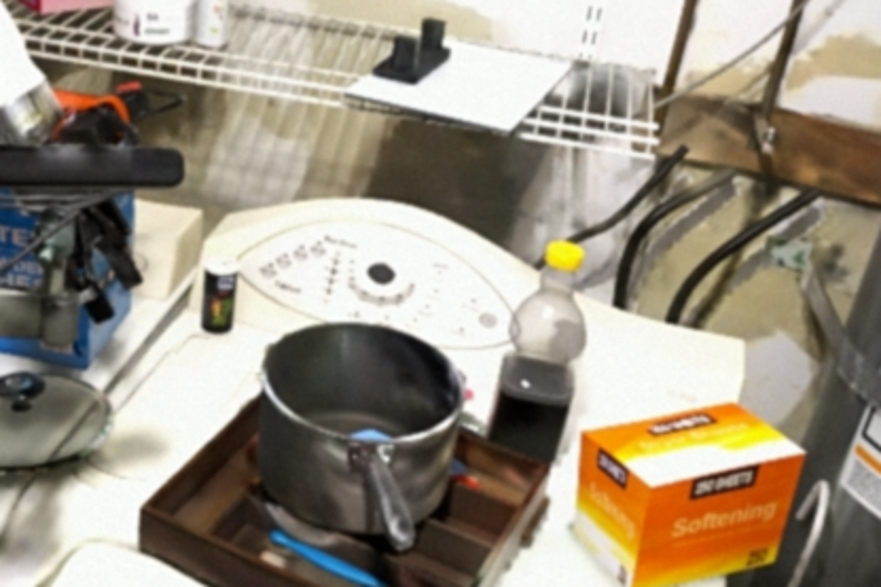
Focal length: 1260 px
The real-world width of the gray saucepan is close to 18.1 centimeters.
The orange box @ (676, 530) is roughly 21.6 centimeters across.
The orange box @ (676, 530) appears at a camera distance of 118.2 centimeters.
